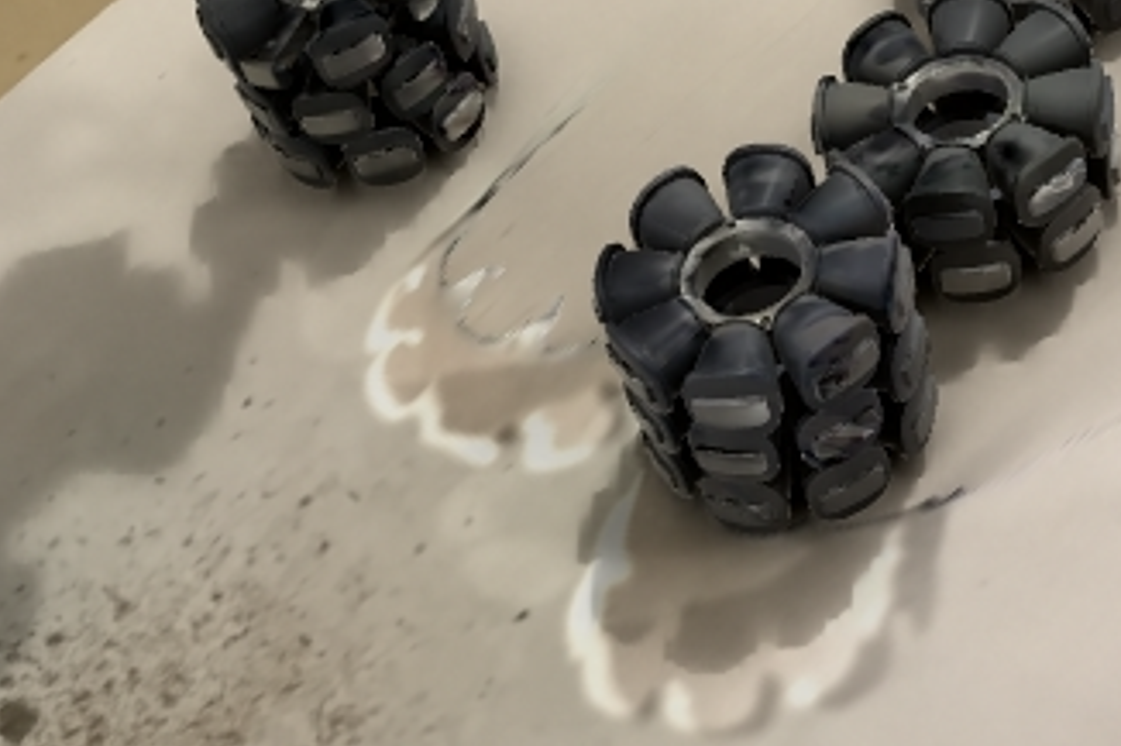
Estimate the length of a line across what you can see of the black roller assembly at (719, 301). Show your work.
True size ≈ 8.7 cm
Edge pixels: (605, 348), (894, 230)
Size in the image = √((894 − 605)² + (348 − 230)²) = 312 px
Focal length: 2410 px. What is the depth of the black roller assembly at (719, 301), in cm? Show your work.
Depth = focal length × true size ÷ size in the image = 2410 × 8.7 ÷ 312 = 67.2 cm
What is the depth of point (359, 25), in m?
0.778
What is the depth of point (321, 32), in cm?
77.9
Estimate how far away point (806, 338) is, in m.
0.647
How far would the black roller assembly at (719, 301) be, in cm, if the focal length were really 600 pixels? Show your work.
Depth = focal length × true size ÷ size in the image = 600 × 8.7 ÷ 312 = 16.7 cm
